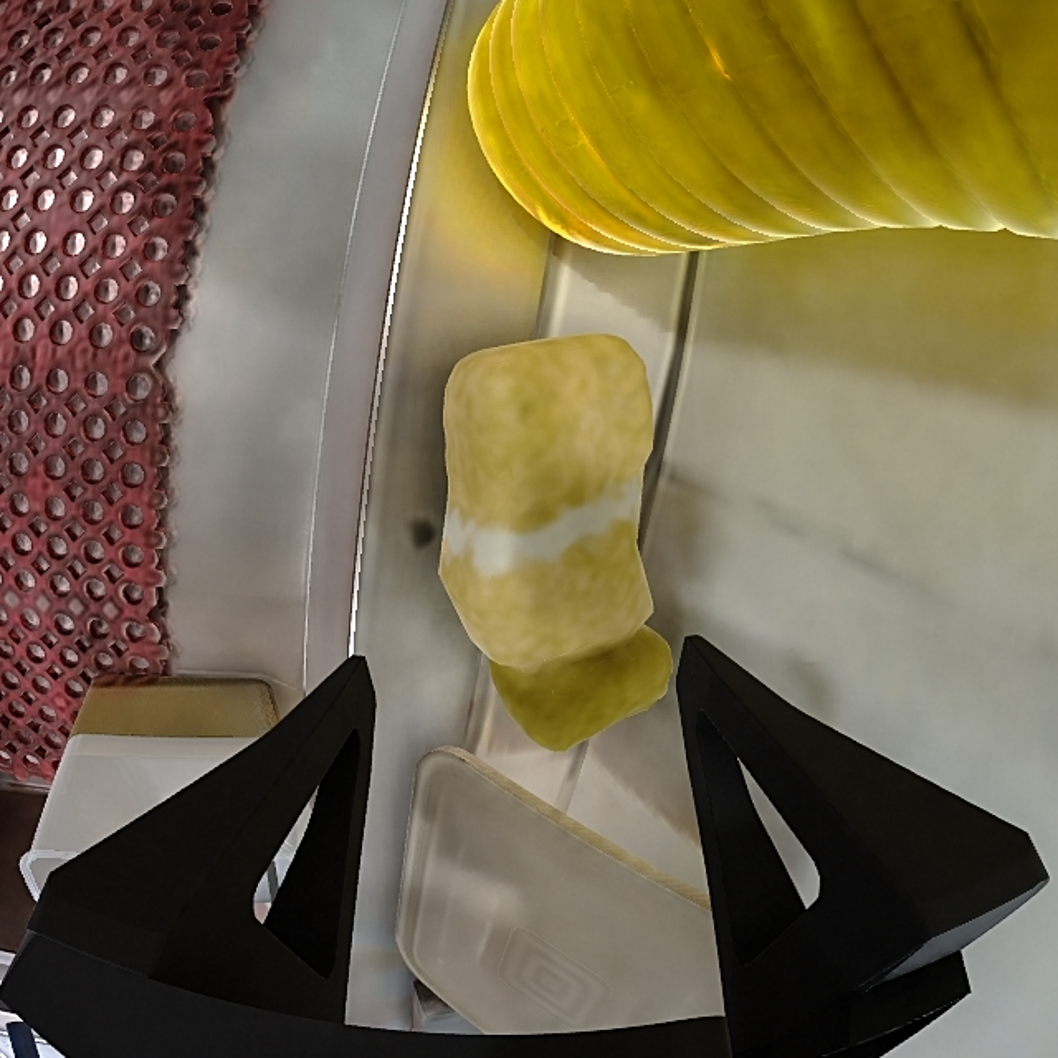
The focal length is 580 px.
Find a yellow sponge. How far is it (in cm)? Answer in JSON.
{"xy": [524, 500], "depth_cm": 12.2}
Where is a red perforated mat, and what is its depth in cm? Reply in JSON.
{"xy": [80, 610], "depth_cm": 27.3}
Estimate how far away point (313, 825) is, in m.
0.092
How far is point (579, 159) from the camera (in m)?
0.095
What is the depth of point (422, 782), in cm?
17.6
